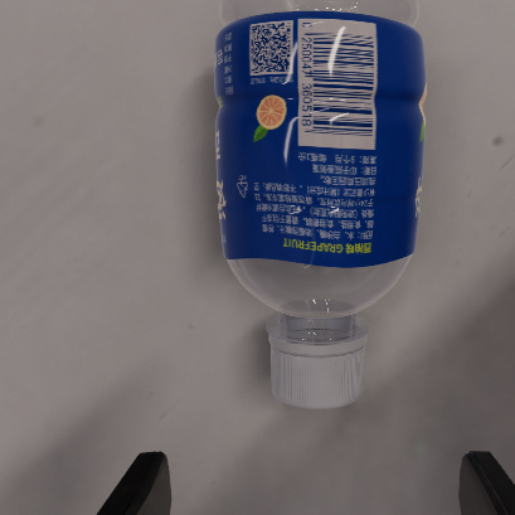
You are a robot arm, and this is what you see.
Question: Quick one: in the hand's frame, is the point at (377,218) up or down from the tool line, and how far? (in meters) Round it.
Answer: The TCP, moving up or down in the end effector's frame to center on the point at (377,218), needs to go 0.05 metres up.

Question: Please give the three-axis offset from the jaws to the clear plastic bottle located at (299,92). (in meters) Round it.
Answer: To get to the clear plastic bottle located at (299,92): 0.00 metres left, 0.08 metres up and 0.05 metres forward.

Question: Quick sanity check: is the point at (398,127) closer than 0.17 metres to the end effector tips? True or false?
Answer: true

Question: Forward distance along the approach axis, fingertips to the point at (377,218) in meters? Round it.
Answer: 0.05 metres in the pointing direction.

